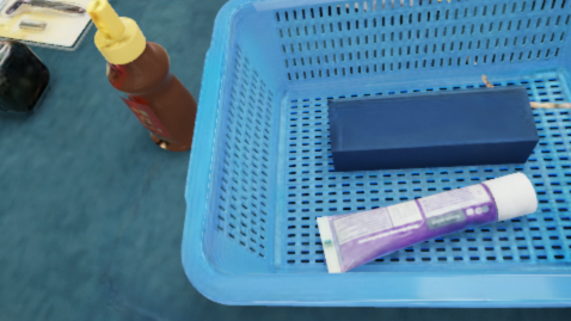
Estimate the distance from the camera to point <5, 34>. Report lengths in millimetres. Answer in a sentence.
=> The camera is 579mm from point <5, 34>.
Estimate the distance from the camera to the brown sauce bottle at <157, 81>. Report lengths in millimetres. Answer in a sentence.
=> The camera is 357mm from the brown sauce bottle at <157, 81>.
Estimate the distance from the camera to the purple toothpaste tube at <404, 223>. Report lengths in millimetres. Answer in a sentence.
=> The camera is 331mm from the purple toothpaste tube at <404, 223>.
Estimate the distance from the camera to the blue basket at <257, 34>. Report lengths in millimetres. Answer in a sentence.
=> The camera is 396mm from the blue basket at <257, 34>.
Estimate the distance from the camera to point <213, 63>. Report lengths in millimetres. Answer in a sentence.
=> The camera is 345mm from point <213, 63>.
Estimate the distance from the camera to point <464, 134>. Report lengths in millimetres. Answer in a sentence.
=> The camera is 346mm from point <464, 134>.
